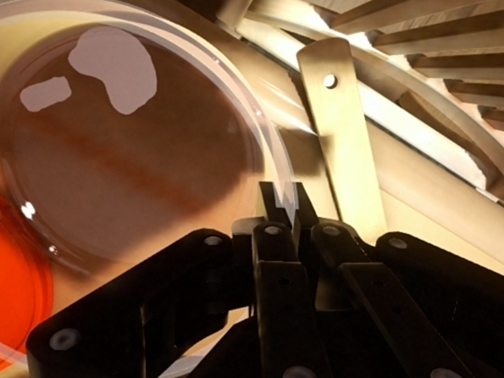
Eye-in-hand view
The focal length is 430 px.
Prompt: Guess how far the wooden spatula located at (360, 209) is from the lens. (in cm)
Response: ~23.7 centimetres

Prompt: What left-right shift would put the TCP in line with the wooden spatula in cm?
Response: 5.7 centimetres right

Prompt: I'd like to know the vertical offset, gripper frame, from my fingers' line to the wooden spatula. (in cm)
Response: 3.2 centimetres down

